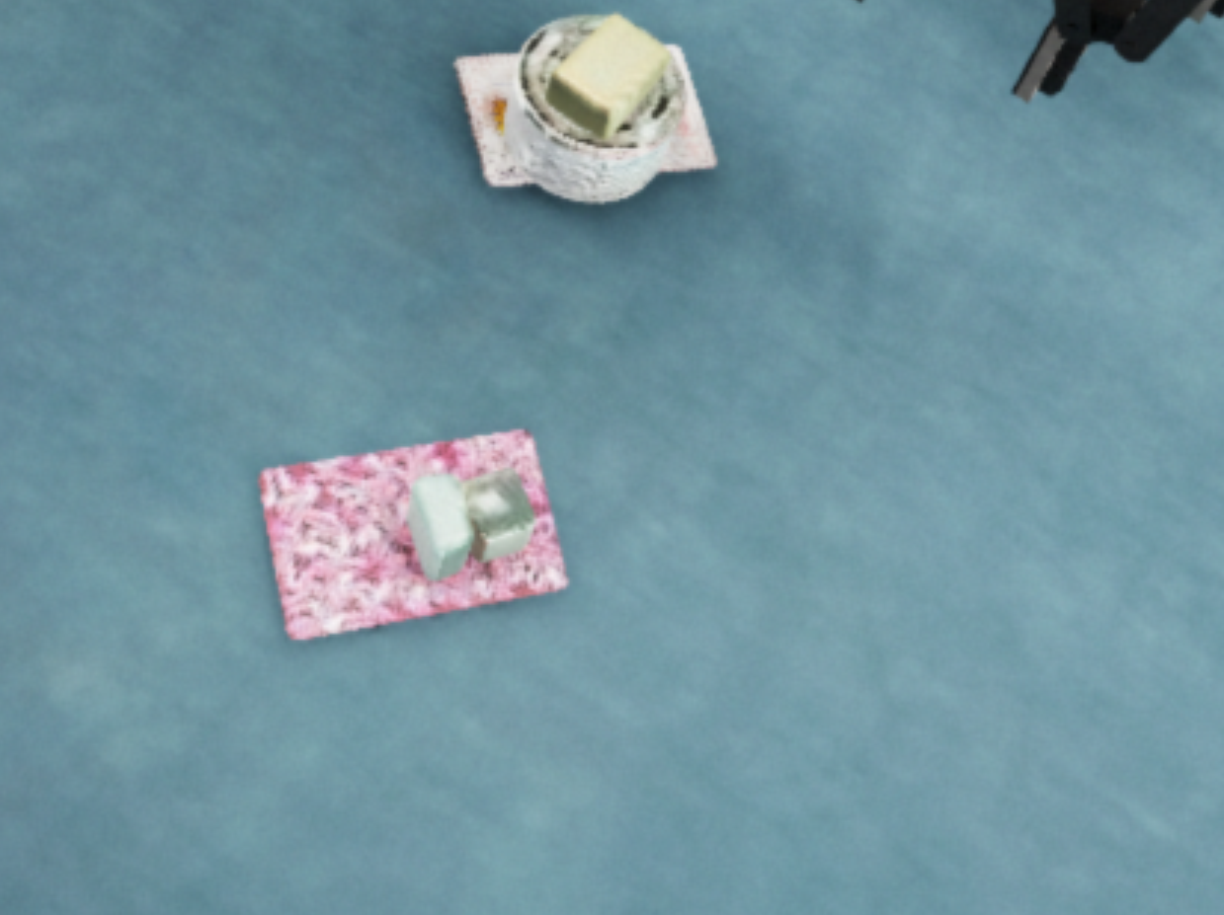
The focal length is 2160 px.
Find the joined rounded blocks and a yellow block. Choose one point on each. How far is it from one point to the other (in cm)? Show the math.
Joined rounded blocks: pixel (490, 531), depth ≈ 65.5 cm
Yellow block: pixel (588, 75), depth ≈ 72.2 cm
Offset in the image plane ≈ 14.3 cm
Depth offset = 72.2 - 65.5 = 6.7 cm
Total distance = sqrt(offset in the image plane^2 + depth offset^2) = sqrt(14.3^2 + 6.7^2) = 15.8 cm
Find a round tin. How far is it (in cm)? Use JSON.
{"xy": [570, 176], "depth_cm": 74.1}
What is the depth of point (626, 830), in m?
0.64
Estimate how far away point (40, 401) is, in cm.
65.9
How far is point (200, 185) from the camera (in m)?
0.72
